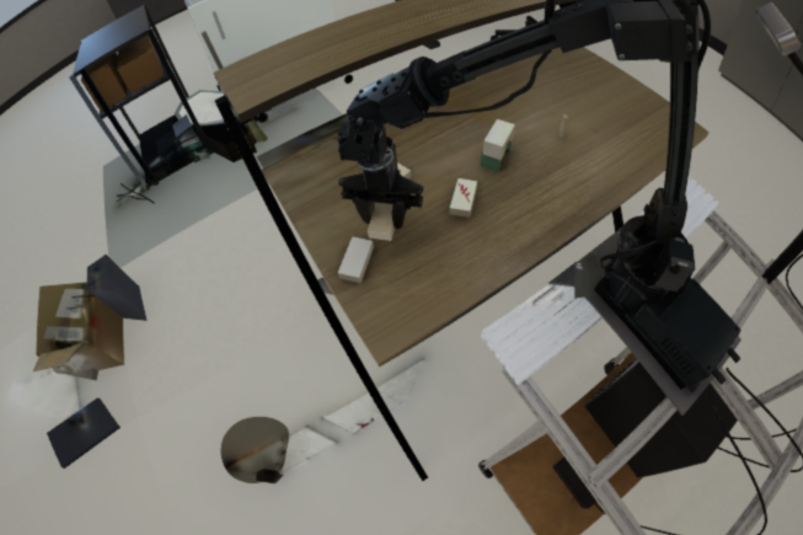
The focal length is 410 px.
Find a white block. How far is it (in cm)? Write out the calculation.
Position in the image: (352, 266)
Opposite edges: (348, 280), (363, 238)
Size in the image = √((363 − 348)² + (280 − 238)²) = 45 px
Physical size ≈ 6.2 cm
Distance = focal length × physical size / size in the image = 410 × 6.2 / 45 = 56.5 cm
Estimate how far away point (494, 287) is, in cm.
50.6
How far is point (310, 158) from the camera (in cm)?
68.9
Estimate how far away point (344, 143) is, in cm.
40.5
